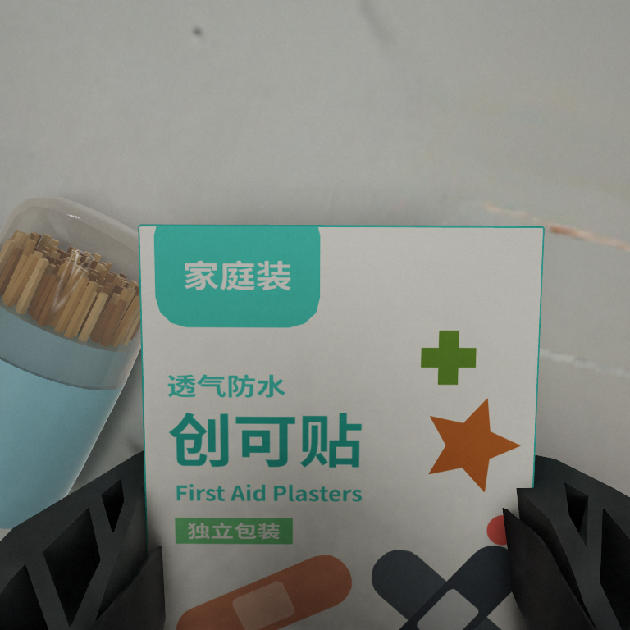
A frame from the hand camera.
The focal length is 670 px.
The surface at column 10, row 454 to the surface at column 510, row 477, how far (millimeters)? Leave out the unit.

112

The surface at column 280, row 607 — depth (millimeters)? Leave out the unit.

117

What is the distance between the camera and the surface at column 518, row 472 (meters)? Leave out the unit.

0.114

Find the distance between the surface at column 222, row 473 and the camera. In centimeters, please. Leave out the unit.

11.4

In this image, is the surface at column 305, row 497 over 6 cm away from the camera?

Yes

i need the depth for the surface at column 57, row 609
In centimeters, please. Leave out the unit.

8.9

